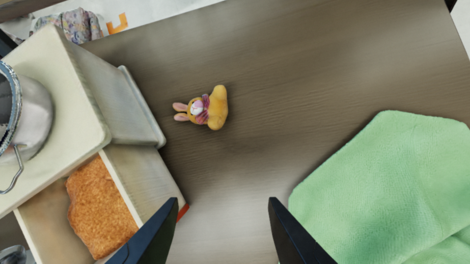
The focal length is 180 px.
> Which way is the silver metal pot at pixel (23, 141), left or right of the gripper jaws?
left
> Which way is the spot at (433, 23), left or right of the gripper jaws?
right
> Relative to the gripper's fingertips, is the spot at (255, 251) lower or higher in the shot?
lower
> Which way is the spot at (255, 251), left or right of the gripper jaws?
right
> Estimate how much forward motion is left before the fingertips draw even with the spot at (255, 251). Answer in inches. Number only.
2.5
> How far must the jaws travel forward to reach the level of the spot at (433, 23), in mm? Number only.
173
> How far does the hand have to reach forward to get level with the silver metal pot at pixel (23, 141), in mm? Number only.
48
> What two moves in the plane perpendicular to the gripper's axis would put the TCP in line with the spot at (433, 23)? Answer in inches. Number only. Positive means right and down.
(10.3, -4.7)
